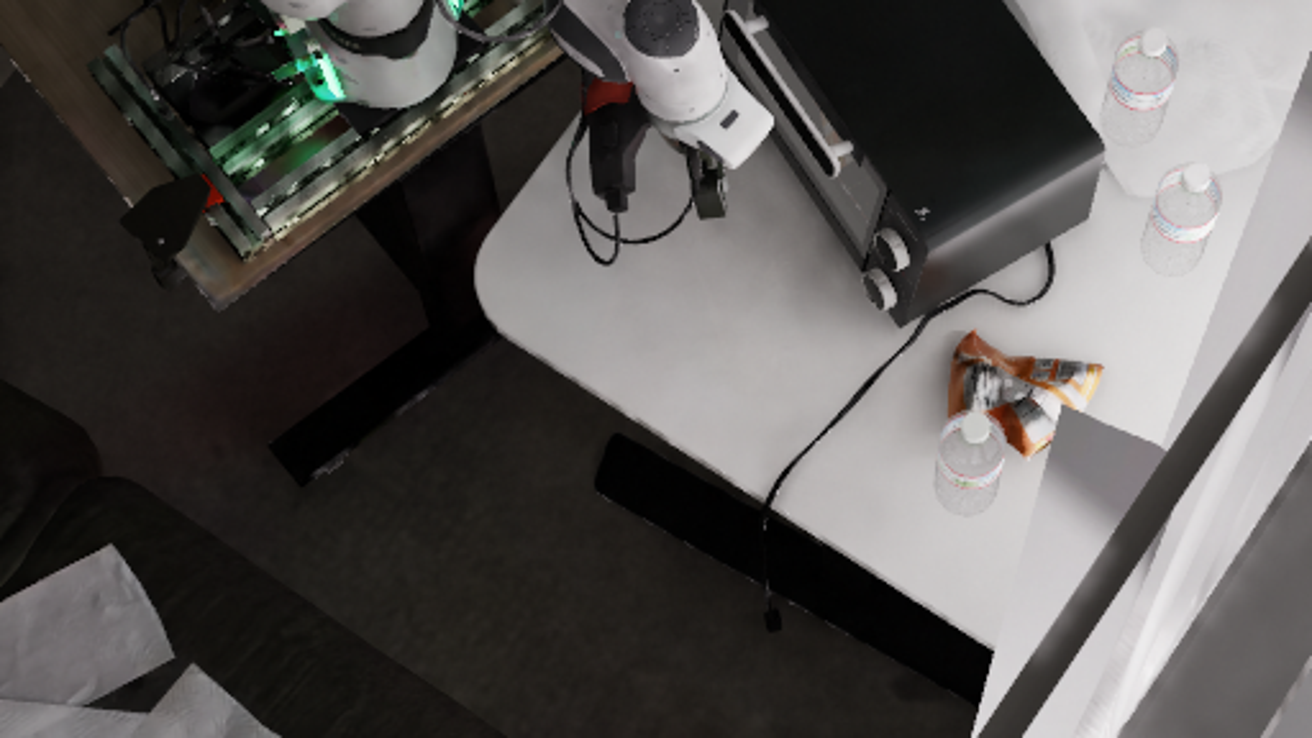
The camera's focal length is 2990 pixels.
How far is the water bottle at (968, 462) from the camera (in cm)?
285.0
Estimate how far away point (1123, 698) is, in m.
2.134
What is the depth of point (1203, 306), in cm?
299.4
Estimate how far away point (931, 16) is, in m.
2.886
